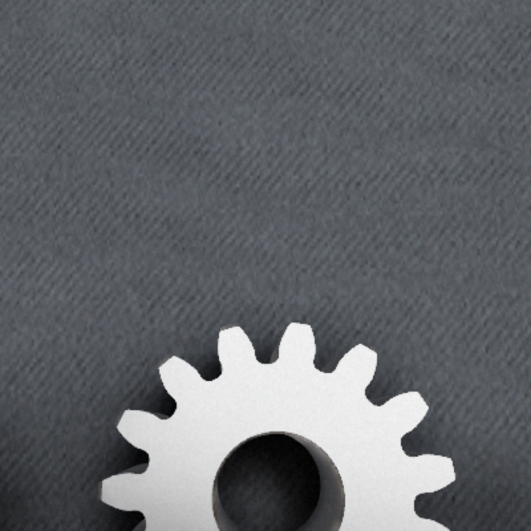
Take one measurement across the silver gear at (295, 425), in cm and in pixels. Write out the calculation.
Physical span ≈ 3.6 cm
Opposite edges: (115, 425), (416, 425)
Apparent span = 416 - 115 = 301 px
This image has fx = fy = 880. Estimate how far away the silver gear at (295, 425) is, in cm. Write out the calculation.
Distance from the camera = focal length · physical span / apparent span = 880 · 3.6 / 301 = 10.5 cm
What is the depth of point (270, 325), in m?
0.133
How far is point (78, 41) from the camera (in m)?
0.142
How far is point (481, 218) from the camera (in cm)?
13.4
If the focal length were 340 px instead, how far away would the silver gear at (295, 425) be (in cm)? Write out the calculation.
Distance from the camera = focal length · physical span / apparent span = 340 · 3.6 / 301 = 4.1 cm
